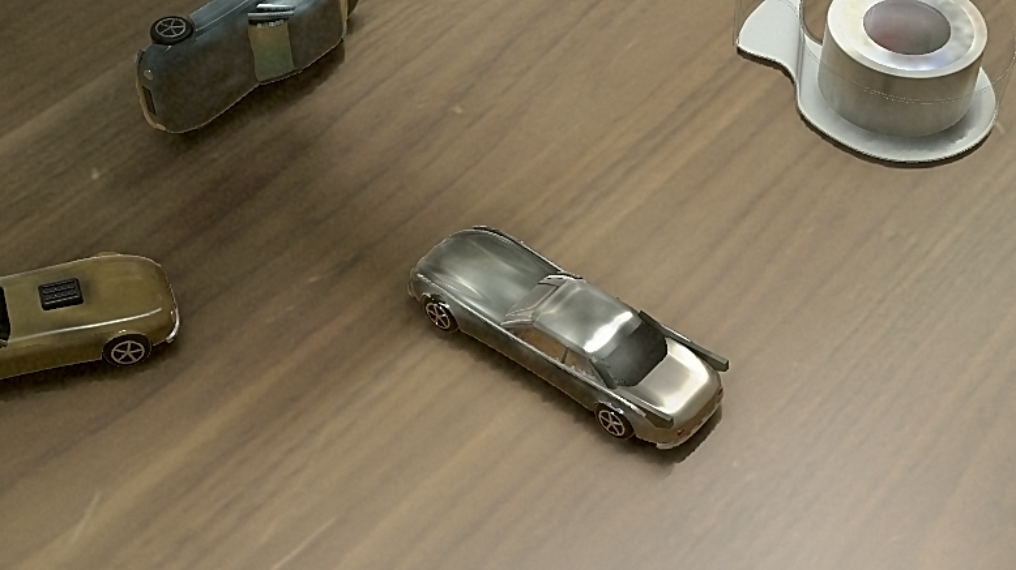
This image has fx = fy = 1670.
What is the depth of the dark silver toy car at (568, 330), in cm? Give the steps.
Actual size ≈ 2.5 cm
Opposite edges: (542, 377), (595, 285)
Size in pixels = √((595 − 542)² + (377 − 285)²) = 106 px
Depth = focal length × actual size / size in pixels = 1670 × 2.5 / 106 = 39.4 cm
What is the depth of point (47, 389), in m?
0.38
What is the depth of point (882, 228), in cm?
42.5
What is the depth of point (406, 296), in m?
0.40
